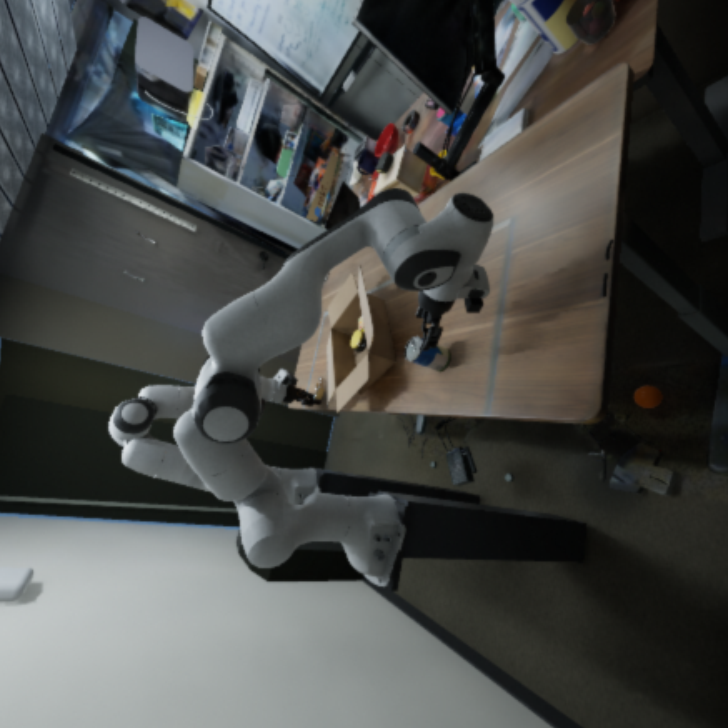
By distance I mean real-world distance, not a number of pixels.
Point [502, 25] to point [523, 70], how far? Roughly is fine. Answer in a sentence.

The actual distance between point [502, 25] and point [523, 70] is close to 1 ft.

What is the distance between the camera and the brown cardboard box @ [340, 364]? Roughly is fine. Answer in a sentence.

Judging by eye, the brown cardboard box @ [340, 364] is 4 ft from the camera.

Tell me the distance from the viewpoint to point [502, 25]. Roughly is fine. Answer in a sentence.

From the lens, point [502, 25] is about 4 ft away.

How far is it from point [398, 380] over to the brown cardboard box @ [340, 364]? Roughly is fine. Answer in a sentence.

A straight line from point [398, 380] to the brown cardboard box @ [340, 364] would be 1 ft long.

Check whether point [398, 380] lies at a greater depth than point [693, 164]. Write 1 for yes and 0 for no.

0

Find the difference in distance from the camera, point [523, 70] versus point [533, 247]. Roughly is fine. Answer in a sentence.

Compared with point [533, 247], point [523, 70] is farther from the lens by 1 ft.

